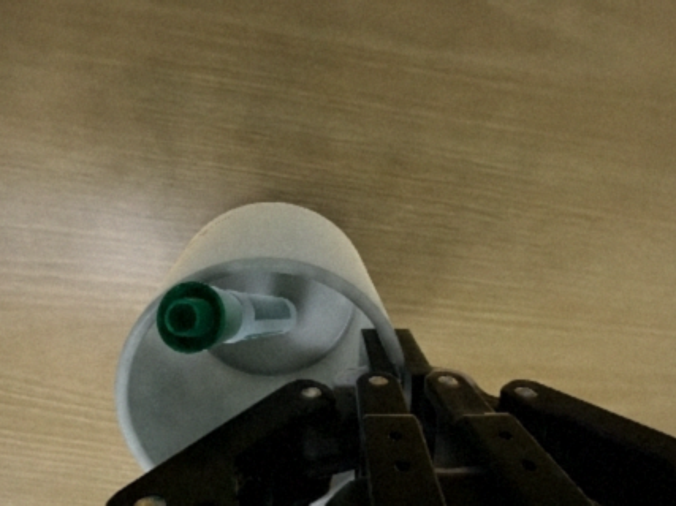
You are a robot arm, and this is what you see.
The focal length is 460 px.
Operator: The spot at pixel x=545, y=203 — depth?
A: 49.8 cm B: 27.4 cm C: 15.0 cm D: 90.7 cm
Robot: B
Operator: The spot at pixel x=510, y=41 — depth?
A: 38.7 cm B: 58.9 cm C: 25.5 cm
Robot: C
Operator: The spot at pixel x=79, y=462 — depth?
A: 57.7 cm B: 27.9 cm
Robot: B
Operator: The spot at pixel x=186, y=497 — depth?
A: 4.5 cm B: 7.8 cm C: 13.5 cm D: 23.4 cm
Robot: B
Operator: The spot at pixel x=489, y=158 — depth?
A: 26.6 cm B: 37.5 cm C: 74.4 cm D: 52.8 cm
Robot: A
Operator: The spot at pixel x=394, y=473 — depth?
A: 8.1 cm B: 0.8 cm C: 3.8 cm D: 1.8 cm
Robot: A
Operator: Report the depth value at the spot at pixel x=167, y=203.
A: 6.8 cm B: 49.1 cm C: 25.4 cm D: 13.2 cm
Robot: C
